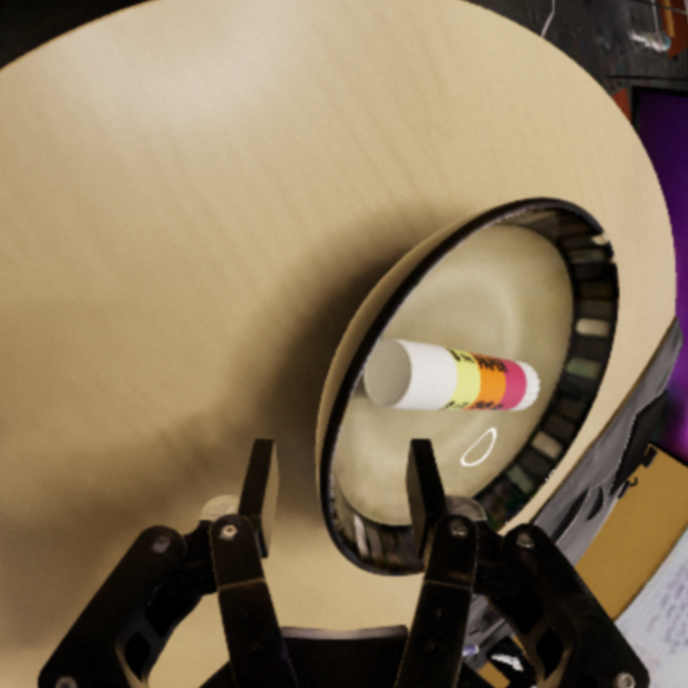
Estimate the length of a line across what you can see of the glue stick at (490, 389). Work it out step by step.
Real size ≈ 2.6 cm
Edge pixels: (488, 409), (494, 357)
Size in pixels = √((494 - 488)² + (409 - 357)²) = 52 px
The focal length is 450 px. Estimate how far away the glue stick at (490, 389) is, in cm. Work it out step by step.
Depth = focal length · real size / size in pixels = 450 · 2.6 / 52 = 22.5 cm
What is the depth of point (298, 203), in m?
0.17
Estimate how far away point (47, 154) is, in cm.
11.2
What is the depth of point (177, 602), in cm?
11.3
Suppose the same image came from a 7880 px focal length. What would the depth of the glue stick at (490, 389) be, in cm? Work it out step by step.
Depth = focal length · real size / size in pixels = 7880 · 2.6 / 52 = 394.0 cm
